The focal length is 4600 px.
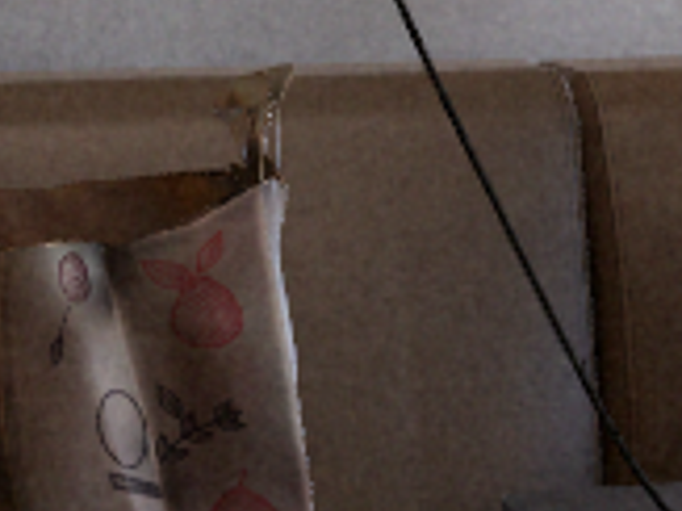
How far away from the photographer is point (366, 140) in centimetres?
321.8

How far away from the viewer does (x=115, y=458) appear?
9.271 ft

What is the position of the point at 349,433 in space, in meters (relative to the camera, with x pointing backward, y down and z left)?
(-3.173, 0.122, -0.006)

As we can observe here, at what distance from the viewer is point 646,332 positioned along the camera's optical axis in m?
3.255

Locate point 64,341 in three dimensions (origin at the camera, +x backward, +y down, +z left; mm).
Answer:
(-2819, 53, 169)

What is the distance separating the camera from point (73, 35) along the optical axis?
330.1 cm

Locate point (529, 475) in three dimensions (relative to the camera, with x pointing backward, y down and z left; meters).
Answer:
(-3.218, 0.153, -0.131)

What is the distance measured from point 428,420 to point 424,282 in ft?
0.316

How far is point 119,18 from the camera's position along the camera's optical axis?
10.852ft

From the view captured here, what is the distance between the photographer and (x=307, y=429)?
3164mm

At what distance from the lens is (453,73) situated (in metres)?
3.276

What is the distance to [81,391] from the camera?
111.04 inches

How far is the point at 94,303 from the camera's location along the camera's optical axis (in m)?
2.838
